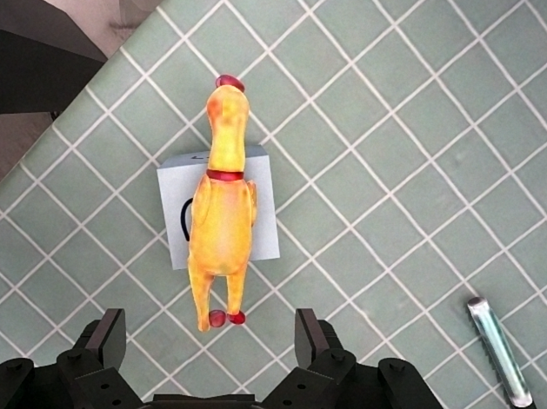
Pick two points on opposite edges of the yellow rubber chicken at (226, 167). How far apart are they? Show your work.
Actual size ≈ 15.1 cm
Opposite edges: (216, 327), (232, 76)
Size in the image = √((232 - 216)² + (327 - 76)²) = 252 px
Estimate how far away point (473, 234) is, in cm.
35.9
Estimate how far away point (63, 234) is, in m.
0.36
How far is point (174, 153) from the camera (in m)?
0.35
